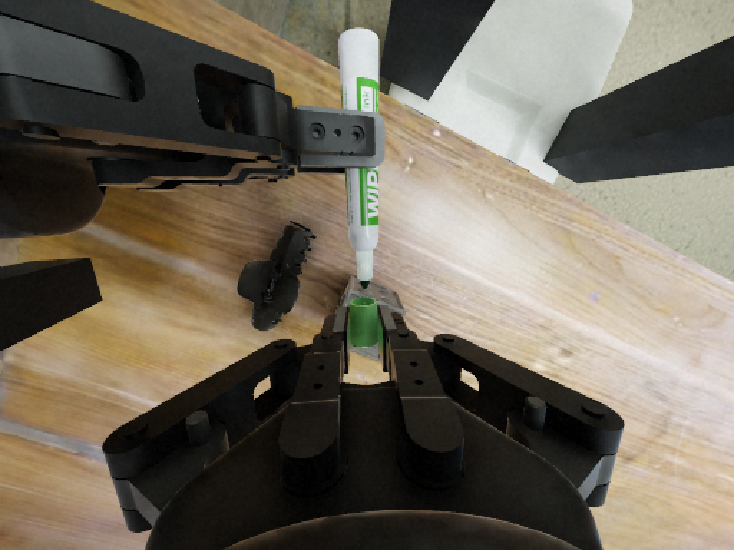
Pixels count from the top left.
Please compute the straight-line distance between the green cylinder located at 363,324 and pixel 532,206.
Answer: 0.223 m.
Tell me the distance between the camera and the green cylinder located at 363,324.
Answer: 0.142 m.
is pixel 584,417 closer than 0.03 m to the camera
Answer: No.
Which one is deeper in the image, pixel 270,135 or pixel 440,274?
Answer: Pixel 440,274.
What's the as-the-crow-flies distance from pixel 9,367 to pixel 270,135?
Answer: 0.426 m.
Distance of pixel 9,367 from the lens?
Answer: 0.277 m.
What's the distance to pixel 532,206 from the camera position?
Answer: 0.257 m.
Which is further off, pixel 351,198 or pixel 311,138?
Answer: Pixel 351,198.
